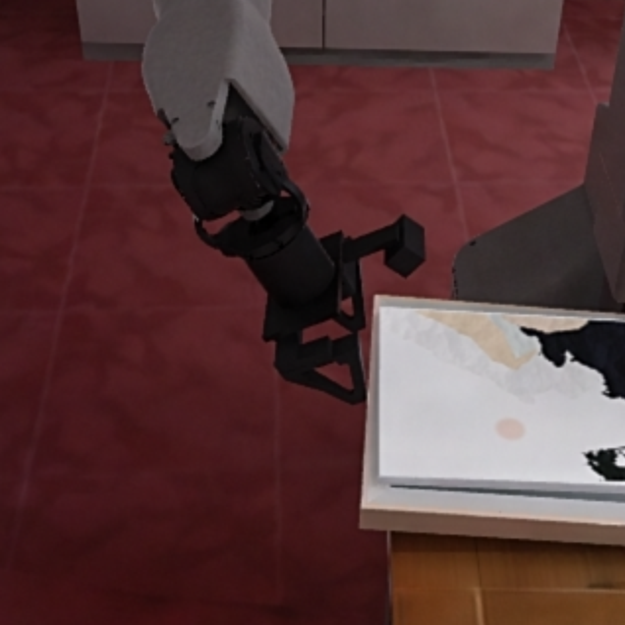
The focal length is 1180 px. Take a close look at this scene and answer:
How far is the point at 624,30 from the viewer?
1360mm

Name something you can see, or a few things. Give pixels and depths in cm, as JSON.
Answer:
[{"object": "white photo panel", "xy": [535, 376], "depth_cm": 103.1}]

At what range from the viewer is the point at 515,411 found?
99.8 cm

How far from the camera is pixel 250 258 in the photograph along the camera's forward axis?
904mm

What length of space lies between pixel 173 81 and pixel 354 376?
0.267m

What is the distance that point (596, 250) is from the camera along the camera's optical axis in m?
1.682

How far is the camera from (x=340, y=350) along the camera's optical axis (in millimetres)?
913

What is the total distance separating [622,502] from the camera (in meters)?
0.962

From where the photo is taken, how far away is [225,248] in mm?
912

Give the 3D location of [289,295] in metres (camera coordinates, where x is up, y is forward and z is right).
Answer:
(0.013, 0.925, -0.017)

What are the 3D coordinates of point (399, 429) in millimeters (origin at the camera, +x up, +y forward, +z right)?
(-97, 979, 73)

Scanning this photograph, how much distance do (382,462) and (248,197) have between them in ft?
0.805

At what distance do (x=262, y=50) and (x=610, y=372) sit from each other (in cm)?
41.7

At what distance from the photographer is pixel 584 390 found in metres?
1.020

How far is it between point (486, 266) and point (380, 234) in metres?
0.910
